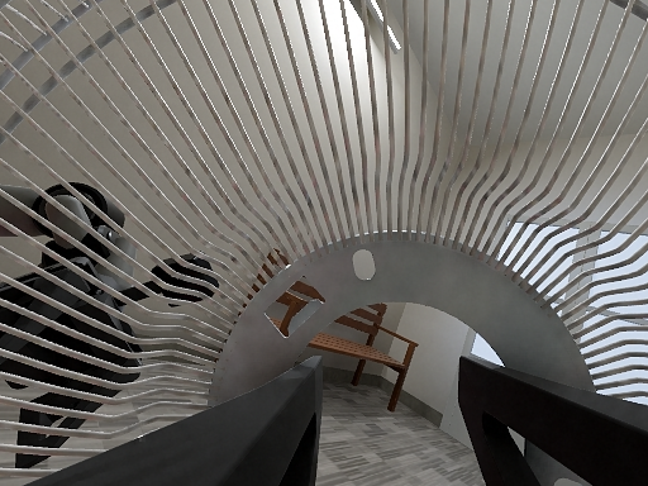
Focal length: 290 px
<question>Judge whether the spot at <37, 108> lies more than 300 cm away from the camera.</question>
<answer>no</answer>
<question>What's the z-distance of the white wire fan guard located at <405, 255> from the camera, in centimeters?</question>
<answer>7.0 cm</answer>
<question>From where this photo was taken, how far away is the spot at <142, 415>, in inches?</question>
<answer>50.3 in</answer>
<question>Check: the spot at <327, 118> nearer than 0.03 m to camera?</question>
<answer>no</answer>
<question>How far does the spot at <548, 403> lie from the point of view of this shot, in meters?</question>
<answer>0.045 m</answer>
